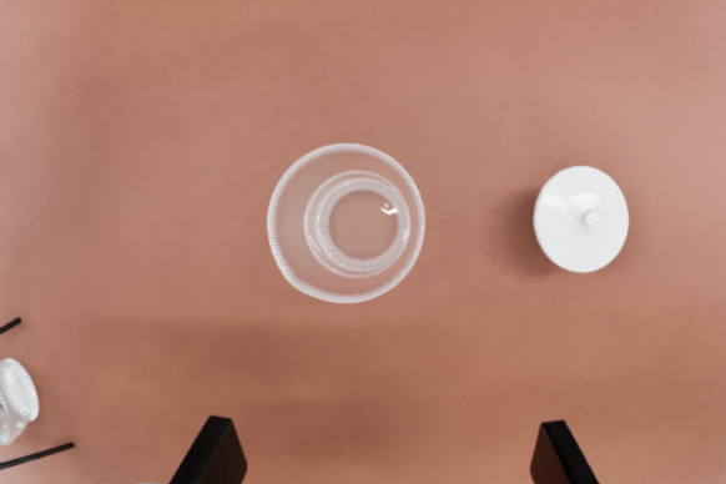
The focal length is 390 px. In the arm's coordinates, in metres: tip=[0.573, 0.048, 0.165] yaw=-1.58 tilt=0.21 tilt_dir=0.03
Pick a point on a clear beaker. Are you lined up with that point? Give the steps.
Clear beaker: pixel (347, 201)
Spot straight below the gripper: (394, 340)
Gap right in the picture ~ -0.022 m
Gap up in the picture ~ 0.075 m
Picture right, in the arm's axes = (cos(yaw), sin(yaw)) = (cos(-1.58), sin(-1.58)) = (-0.009, -1.000)
Picture up, in the arm's axes = (-sin(yaw), cos(yaw)) = (1.000, -0.009)
Move = gap right * picture right + gap up * picture up = -0.022 * (-0.009, -1.000) + 0.075 * (1.000, -0.009) = (0.075, 0.021) m
Target = tip + move = (0.573, 0.048) + (0.075, 0.021) = (0.648, 0.069) m
Distance to move = sqrt(0.075**2 + 0.021**2) = 0.078 m
Lined up (within 0.02 m)? 0.078 >= 0.02, so no
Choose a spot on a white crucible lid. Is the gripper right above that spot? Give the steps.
White crucible lid: pixel (599, 210)
Spot straight below the gripper: (394, 340)
Gap right in the picture ~ 0.098 m
Gap up in the picture ~ 0.071 m
Picture right, in the arm's axes = (cos(yaw), sin(yaw)) = (cos(-1.58), sin(-1.58)) = (-0.009, -1.000)
Picture up, in the arm's axes = (-sin(yaw), cos(yaw)) = (1.000, -0.009)
Move = gap right * picture right + gap up * picture up = 0.098 * (-0.009, -1.000) + 0.071 * (1.000, -0.009) = (0.070, -0.099) m
Target = tip + move = (0.573, 0.048) + (0.070, -0.099) = (0.643, -0.051) m
Distance to move = sqrt(0.070**2 + (-0.099)**2) = 0.121 m
Lined up (within 0.02 m)? 0.121 >= 0.02, so no
